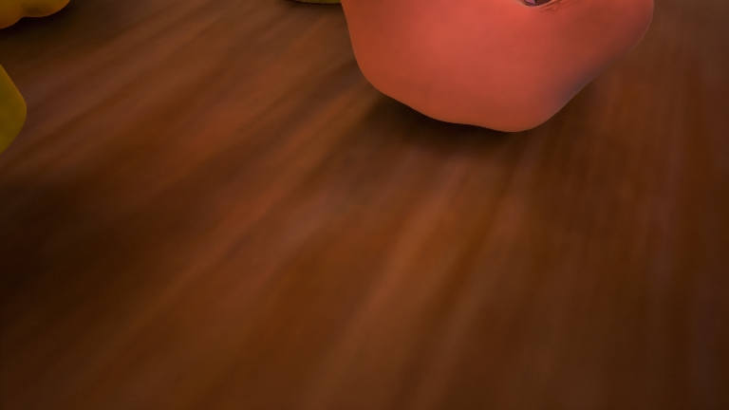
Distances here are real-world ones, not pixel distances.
Q: distance between pixel (693, 273) and pixel (389, 79)?
Answer: 5.9 cm
How far is pixel (389, 79) from where the picture was taken?
Answer: 7.8 cm
Between pixel (211, 266) and pixel (580, 41), how far is it?
Answer: 6.8 cm
Quick check: how far is pixel (460, 311) from pixel (690, 148)?
Answer: 6.4 cm
